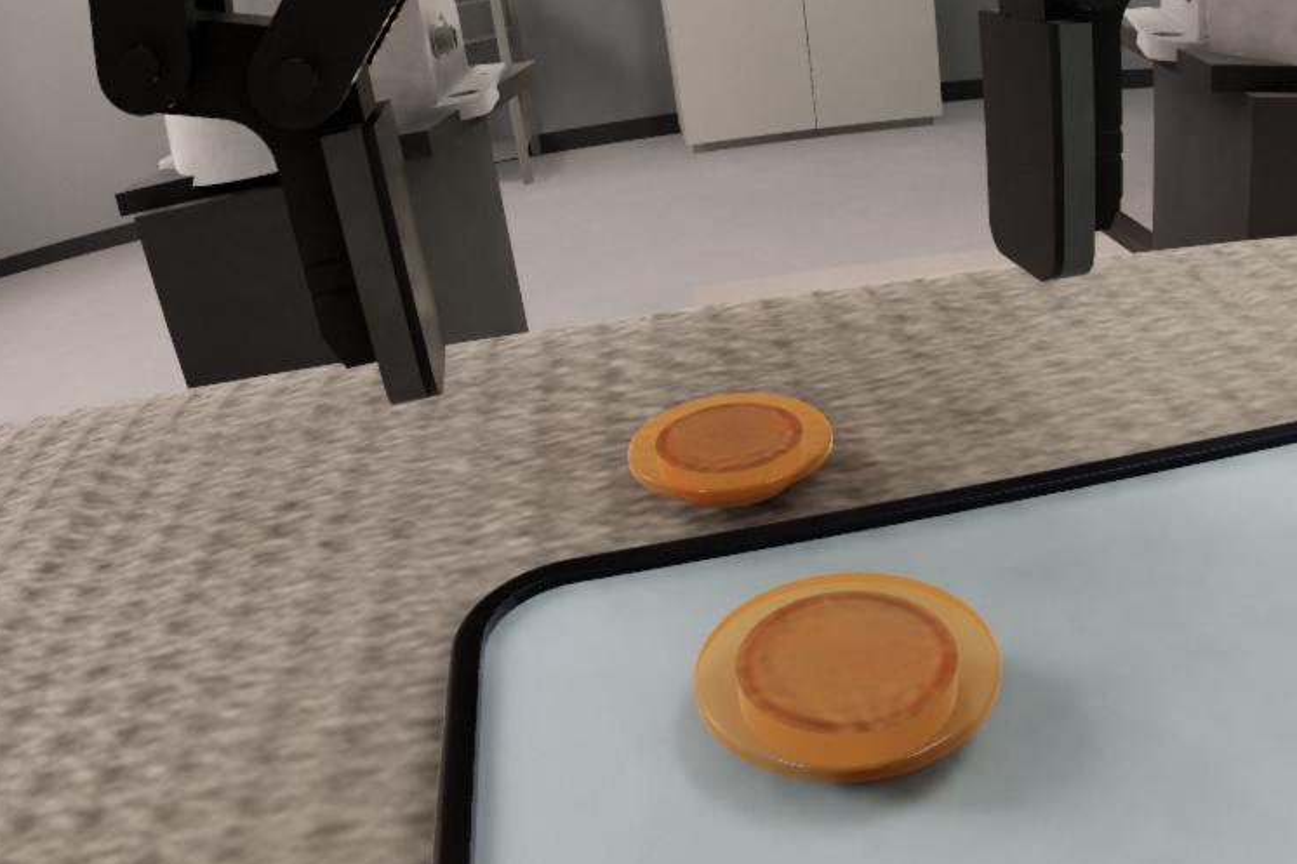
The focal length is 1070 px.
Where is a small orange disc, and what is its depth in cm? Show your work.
Pixel: (769, 442)
Opposite edges: (629, 450), (830, 450)
Size in the image = 830 − 629 = 201 px
Actual size ≈ 2.9 cm
Depth = focal length × actual size ÷ size in the image = 1070 × 2.9 ÷ 201 = 15.4 cm
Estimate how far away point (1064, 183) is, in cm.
13.5
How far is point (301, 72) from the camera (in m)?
0.110
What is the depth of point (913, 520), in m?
0.134
